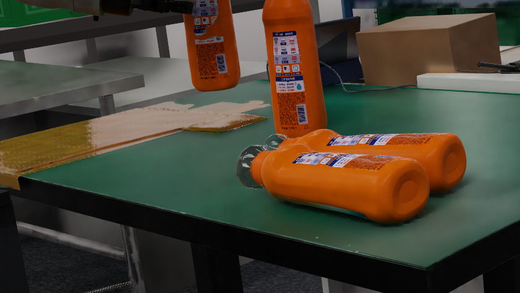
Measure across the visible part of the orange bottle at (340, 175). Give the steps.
Physical size ≈ 7.6 cm
Endpoints: (336, 211), (344, 153)
Size in pixels = √((344 − 336)² + (211 − 153)²) = 59 px
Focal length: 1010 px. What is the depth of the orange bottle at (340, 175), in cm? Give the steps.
Depth = focal length × physical size ÷ size in pixels = 1010 × 7.6 ÷ 59 = 130.1 cm
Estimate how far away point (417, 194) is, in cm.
121.1
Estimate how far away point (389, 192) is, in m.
1.176
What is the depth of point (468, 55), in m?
2.145
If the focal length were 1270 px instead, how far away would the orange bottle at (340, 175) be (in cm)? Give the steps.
Depth = focal length × physical size ÷ size in pixels = 1270 × 7.6 ÷ 59 = 163.6 cm
